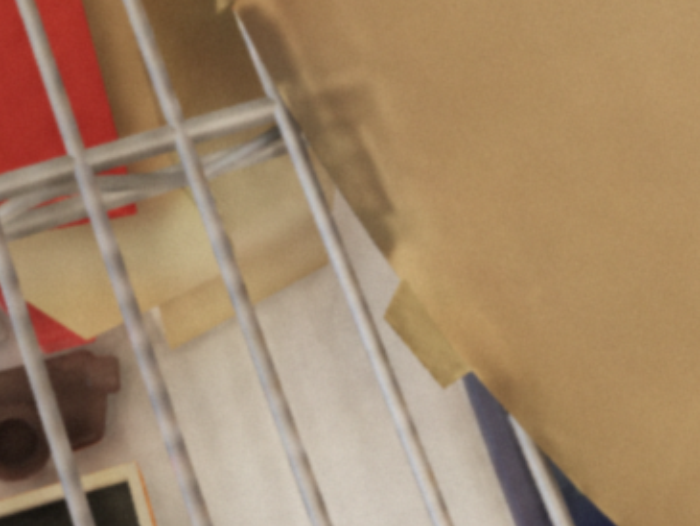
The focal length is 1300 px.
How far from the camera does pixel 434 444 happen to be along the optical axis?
66.5 cm

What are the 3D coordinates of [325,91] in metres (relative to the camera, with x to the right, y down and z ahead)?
(-0.005, -0.032, 0.245)

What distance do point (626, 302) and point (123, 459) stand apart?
0.470m

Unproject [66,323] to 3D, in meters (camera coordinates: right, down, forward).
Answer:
(-0.120, 0.026, 0.545)

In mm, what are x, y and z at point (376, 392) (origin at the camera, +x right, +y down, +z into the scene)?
(14, 67, 672)

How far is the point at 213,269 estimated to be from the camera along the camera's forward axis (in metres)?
0.565

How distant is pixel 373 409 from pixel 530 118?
46.0cm

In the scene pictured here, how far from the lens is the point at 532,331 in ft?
0.745

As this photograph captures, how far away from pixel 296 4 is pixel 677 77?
0.079 meters

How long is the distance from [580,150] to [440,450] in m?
0.464

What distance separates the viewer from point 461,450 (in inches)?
26.21

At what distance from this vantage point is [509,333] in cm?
23.0

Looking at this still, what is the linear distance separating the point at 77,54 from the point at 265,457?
0.248 metres

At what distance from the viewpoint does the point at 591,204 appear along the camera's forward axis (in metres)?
0.215

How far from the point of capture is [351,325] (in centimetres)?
68.3

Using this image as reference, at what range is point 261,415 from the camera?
2.172 ft

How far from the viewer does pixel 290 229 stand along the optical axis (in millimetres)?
617
